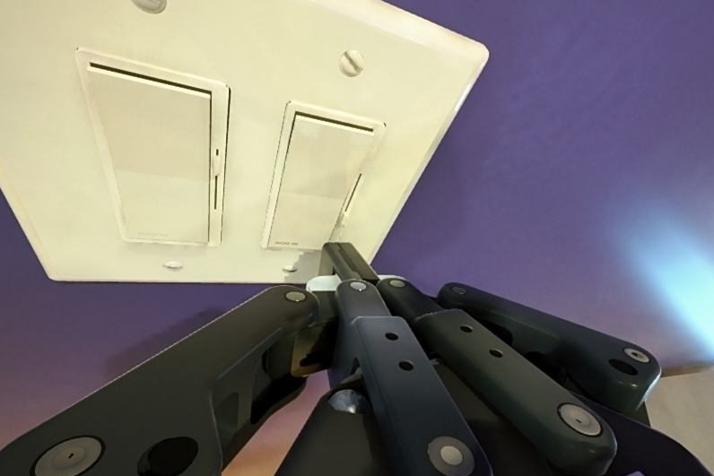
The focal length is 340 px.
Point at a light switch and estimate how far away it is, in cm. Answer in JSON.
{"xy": [313, 159], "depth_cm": 11.1}
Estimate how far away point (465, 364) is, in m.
0.069
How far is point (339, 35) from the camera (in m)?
0.088
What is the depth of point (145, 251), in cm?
13.0
